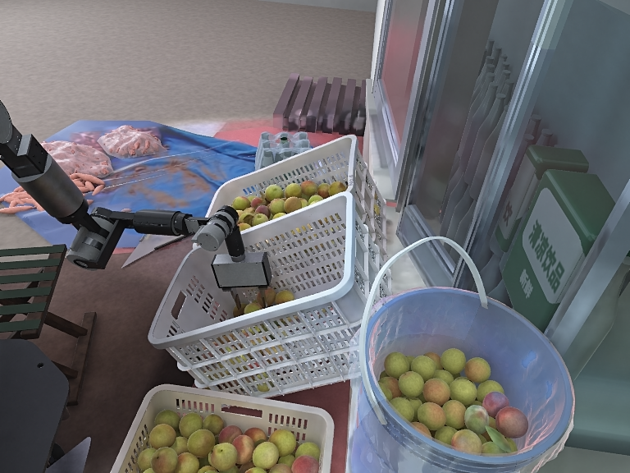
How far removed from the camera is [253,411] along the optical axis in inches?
49.22

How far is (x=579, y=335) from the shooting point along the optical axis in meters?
0.81

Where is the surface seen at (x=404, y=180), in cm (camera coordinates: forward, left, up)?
(160.8, -29.8, 18.8)

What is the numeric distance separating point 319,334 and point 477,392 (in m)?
0.33

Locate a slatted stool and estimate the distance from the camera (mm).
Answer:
(44, 281), 1169 mm

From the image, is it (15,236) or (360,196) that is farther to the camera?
(15,236)

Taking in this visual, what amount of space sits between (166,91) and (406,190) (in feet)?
6.31

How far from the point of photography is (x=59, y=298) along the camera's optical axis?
150.7cm

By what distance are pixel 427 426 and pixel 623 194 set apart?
47.3 cm

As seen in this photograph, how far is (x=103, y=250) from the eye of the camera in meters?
1.17

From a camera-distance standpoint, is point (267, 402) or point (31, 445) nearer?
point (31, 445)

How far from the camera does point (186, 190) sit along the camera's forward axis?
2007mm

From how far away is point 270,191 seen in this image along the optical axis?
5.166 feet

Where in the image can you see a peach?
(392,365)

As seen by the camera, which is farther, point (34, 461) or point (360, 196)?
point (360, 196)

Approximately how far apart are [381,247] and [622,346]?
0.67 meters

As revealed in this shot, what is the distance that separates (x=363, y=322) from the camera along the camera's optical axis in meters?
0.71

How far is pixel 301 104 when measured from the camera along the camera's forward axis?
261.7cm

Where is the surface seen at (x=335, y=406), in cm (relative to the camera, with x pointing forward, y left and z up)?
(127.7, -5.6, -45.2)

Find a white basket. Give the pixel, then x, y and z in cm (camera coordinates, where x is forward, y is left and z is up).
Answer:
(347, 295), at (96.4, -6.5, -11.8)
